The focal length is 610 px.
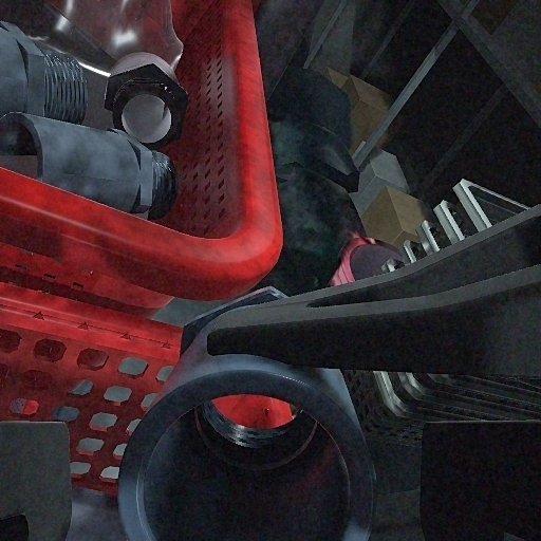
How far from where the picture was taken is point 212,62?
0.281 metres

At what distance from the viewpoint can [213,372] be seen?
0.255 feet

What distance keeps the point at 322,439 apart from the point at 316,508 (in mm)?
19

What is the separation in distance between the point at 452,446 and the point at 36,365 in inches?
5.09

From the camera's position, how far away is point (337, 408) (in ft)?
0.254

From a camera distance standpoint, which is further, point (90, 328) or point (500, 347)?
point (90, 328)

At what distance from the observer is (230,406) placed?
0.185 metres

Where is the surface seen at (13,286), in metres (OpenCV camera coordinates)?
(-0.067, 0.004, 0.159)

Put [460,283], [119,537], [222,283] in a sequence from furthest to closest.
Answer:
[119,537] > [222,283] > [460,283]

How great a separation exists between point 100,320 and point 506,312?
119 mm

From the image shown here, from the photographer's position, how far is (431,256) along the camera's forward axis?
0.110m

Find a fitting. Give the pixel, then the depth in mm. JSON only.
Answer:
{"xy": [157, 78], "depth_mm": 251}

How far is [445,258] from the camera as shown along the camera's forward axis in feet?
0.340

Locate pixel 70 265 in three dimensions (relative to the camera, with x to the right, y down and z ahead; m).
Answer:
(-0.053, -0.001, 0.164)

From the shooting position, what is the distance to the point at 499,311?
0.071m

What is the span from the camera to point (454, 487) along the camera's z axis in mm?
68

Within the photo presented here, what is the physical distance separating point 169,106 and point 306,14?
12.3 centimetres

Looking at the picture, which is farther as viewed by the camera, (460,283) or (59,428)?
(460,283)
